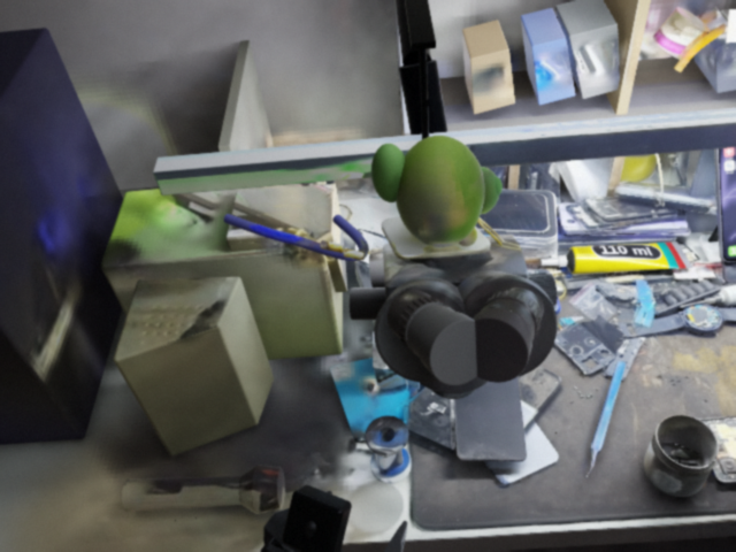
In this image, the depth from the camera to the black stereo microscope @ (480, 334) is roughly 417 millimetres.
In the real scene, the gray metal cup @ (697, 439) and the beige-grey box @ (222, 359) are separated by 476 millimetres, point to point.
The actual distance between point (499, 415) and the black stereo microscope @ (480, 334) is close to 352 millimetres.
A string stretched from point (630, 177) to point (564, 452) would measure 467 millimetres.
